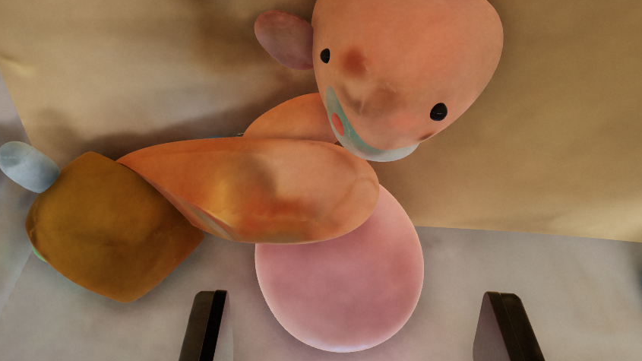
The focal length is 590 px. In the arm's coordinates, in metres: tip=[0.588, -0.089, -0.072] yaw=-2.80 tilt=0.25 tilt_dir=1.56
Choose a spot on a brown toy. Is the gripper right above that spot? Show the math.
Brown toy: pixel (108, 221)
Going straight down, the gripper lands at: (351, 288)
Error right in the image ~ -0.058 m
Error up in the image ~ 0.009 m
Image right, in the arm's axes = (cos(yaw), sin(yaw)) = (cos(-2.80), sin(-2.80)) = (-0.942, -0.335)
Image up, in the arm's axes = (-sin(yaw), cos(yaw)) = (0.335, -0.942)
Move = error right * image right + error up * image up = -0.058 * (-0.942, -0.335) + 0.009 * (0.335, -0.942) = (0.058, 0.011) m
Target = tip + move = (0.588, -0.089) + (0.058, 0.011) = (0.646, -0.078) m
Length of the move = sqrt(0.058**2 + 0.011**2) = 0.059 m
Lined up (within 0.02 m)? 0.059 >= 0.02, so no
